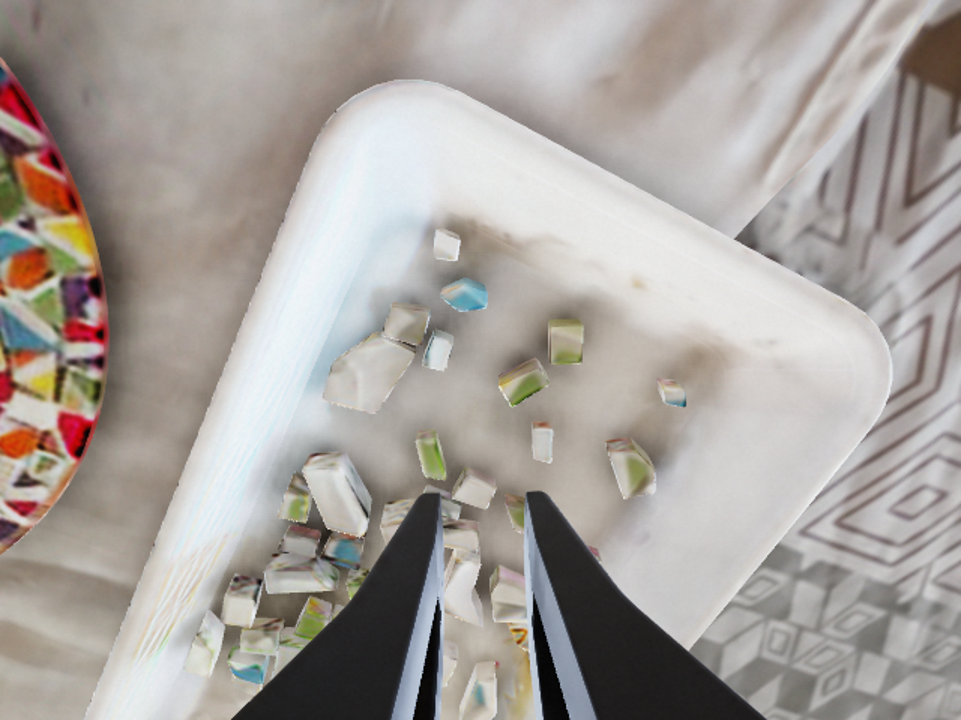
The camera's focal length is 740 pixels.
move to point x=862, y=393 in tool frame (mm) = right 97, down 23, forward 67
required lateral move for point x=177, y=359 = left
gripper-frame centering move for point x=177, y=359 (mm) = left 86, down 29
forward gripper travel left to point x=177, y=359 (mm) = 98
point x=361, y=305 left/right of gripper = left
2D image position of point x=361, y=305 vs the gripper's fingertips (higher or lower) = higher
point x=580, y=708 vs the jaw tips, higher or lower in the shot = lower
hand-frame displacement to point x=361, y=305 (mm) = left 31, down 11, forward 95
